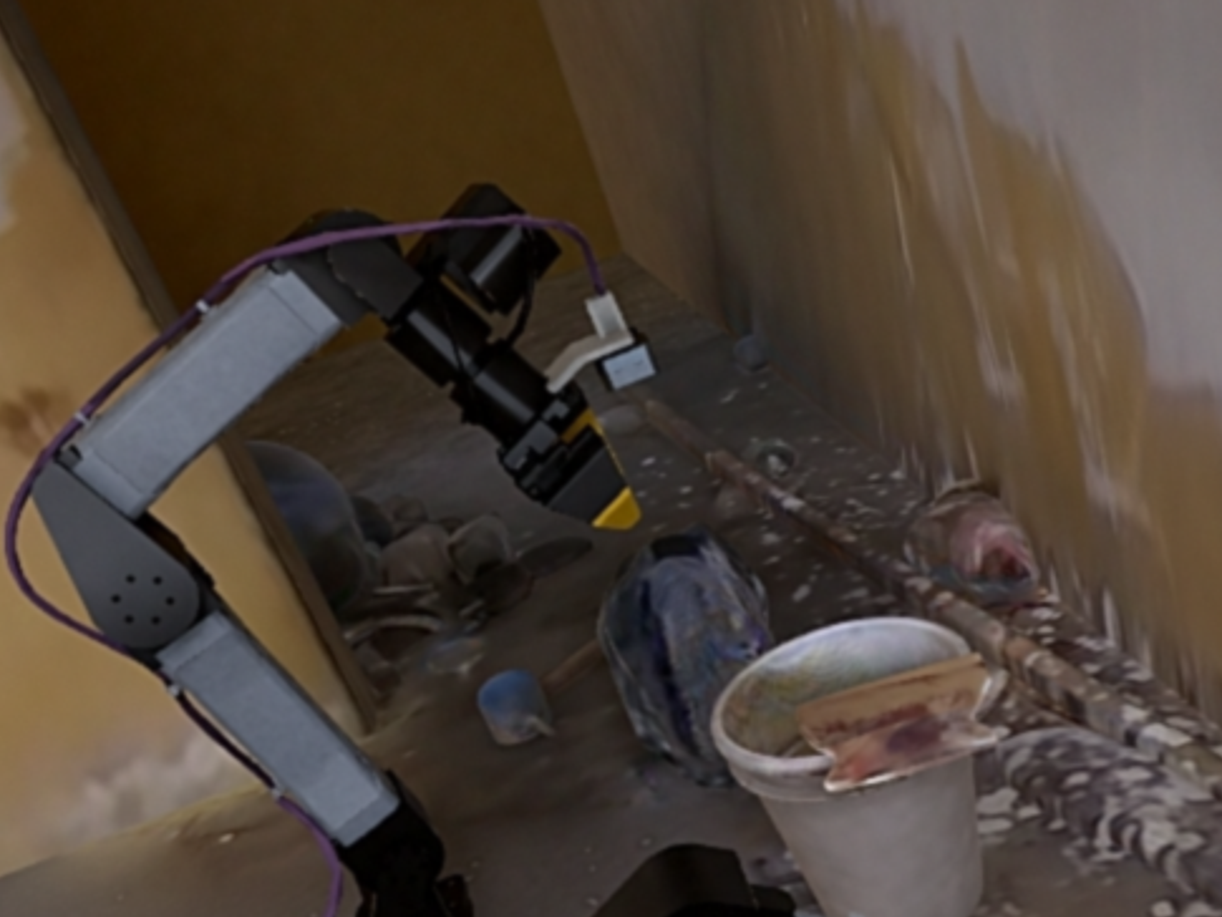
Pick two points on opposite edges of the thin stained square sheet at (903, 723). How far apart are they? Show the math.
Actual span ≈ 10.7 cm
Opposite edges: (816, 748), (982, 701)
Span in the image = √((982 − 816)² + (748 − 701)²) = 173 px
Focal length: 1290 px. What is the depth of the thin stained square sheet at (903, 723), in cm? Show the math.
Distance from the camera = focal length × actual span ÷ span in the image = 1290 × 10.7 ÷ 173 = 79.8 cm
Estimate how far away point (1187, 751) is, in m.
0.962
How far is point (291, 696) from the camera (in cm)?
88.5
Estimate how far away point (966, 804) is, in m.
0.878
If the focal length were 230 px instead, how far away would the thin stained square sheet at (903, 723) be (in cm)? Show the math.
Distance from the camera = focal length × actual span ÷ span in the image = 230 × 10.7 ÷ 173 = 14.2 cm
